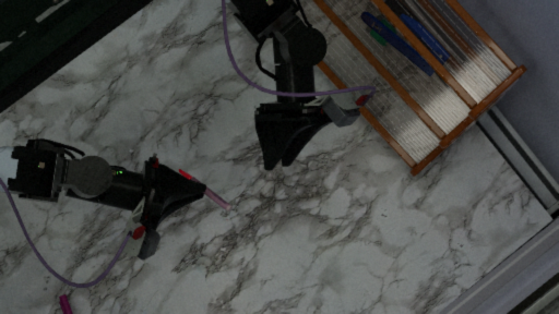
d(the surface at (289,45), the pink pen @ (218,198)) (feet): 1
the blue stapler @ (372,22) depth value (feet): 10
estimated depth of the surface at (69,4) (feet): 10
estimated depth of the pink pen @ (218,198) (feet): 9
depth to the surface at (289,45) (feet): 9
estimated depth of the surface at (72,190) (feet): 9
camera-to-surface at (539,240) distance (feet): 10
